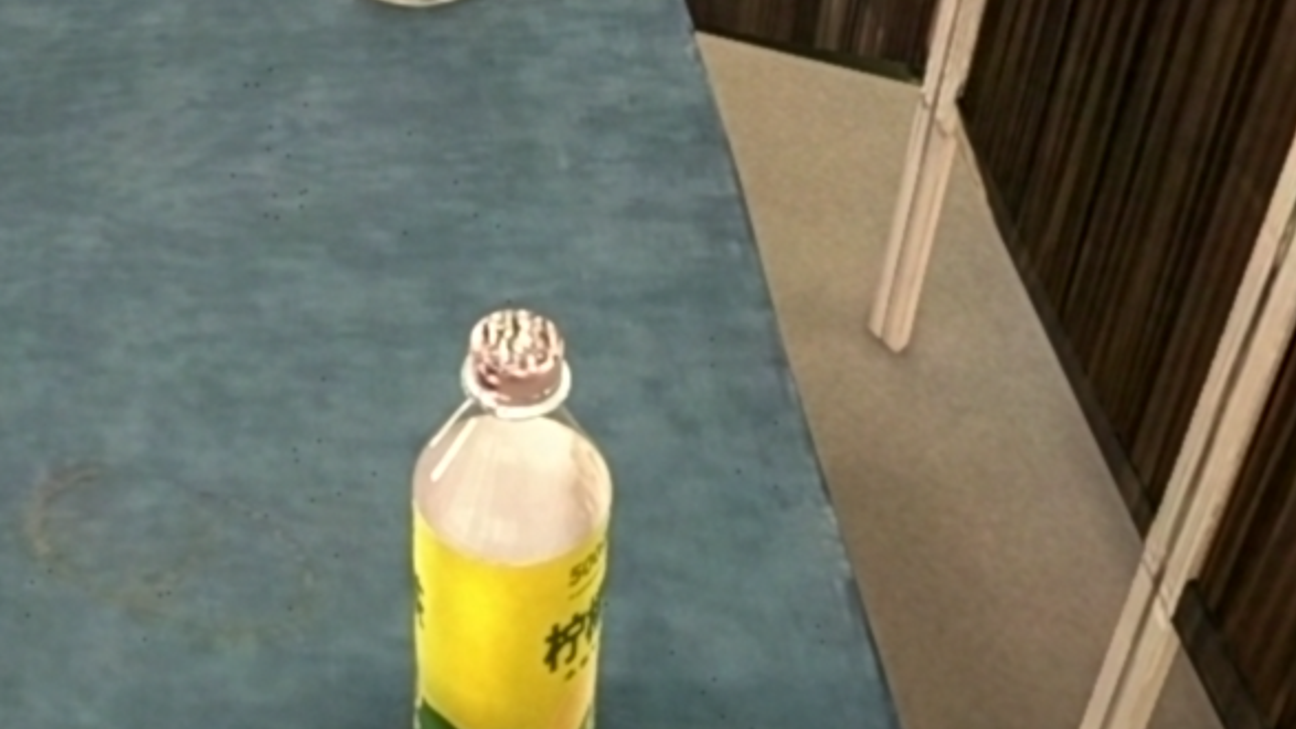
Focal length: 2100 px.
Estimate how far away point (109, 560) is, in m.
0.803
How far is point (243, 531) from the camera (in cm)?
81.7
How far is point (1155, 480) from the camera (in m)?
1.440
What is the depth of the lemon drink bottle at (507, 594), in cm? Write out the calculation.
Real size ≈ 5.9 cm
Opposite edges: (415, 594), (602, 594)
Size in the image = 602 - 415 = 187 px
Distance = focal length * real size / size in the image = 2100 * 5.9 / 187 = 66.3 cm
